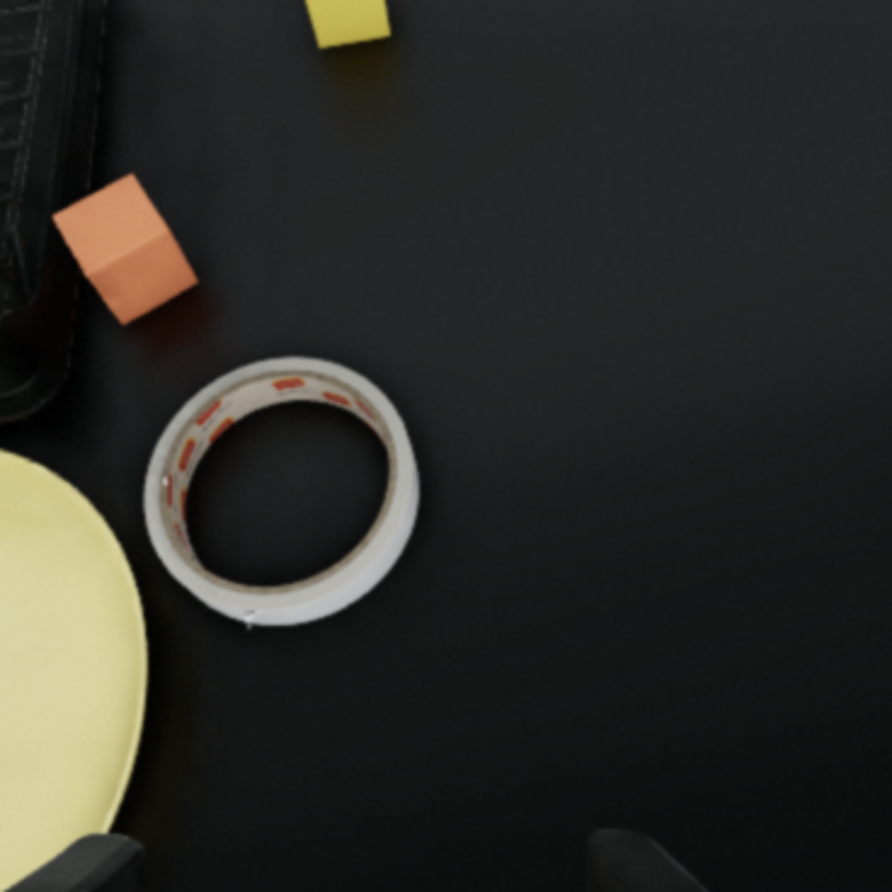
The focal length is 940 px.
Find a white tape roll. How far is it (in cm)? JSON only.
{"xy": [367, 570], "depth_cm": 29.9}
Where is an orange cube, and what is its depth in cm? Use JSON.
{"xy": [117, 214], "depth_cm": 35.8}
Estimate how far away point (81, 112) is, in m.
0.422
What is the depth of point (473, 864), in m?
0.271
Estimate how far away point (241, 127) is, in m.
0.423
